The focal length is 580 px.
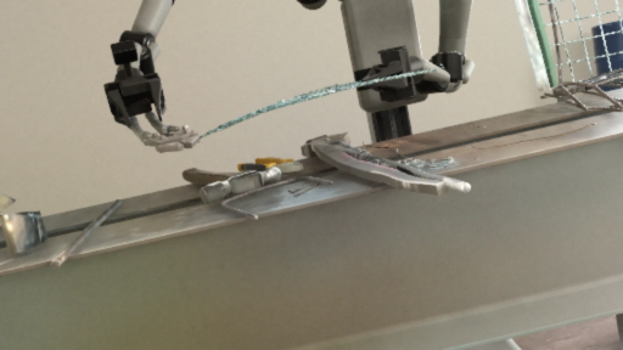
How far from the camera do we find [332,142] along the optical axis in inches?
43.08

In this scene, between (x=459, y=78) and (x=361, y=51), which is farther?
(x=361, y=51)

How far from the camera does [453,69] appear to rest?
1.194 meters

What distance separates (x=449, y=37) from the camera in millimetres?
1427

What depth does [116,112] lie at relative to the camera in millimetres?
1081

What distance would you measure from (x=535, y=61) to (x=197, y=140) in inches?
27.66

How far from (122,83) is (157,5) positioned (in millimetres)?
268

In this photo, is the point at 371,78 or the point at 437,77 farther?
the point at 437,77

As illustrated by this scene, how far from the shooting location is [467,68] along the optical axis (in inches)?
56.39

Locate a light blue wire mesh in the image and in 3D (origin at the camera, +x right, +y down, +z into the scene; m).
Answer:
(220, 126), at (-0.159, -0.084, 1.013)

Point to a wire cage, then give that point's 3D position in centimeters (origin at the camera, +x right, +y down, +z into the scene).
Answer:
(544, 73), at (45.9, -20.0, 114.0)

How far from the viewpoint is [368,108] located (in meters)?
1.437

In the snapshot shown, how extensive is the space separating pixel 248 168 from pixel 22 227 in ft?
1.335

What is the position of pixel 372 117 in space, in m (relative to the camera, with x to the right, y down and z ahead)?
(0.166, -0.157, 1.567)

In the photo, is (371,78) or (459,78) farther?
(459,78)

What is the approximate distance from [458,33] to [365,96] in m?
0.273

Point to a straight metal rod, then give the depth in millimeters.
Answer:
(55, 261), 719 millimeters

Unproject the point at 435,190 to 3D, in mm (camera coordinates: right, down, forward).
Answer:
(136, 17, 637)

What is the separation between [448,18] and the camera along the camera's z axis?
139.9 cm

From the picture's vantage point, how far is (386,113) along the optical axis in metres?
1.567
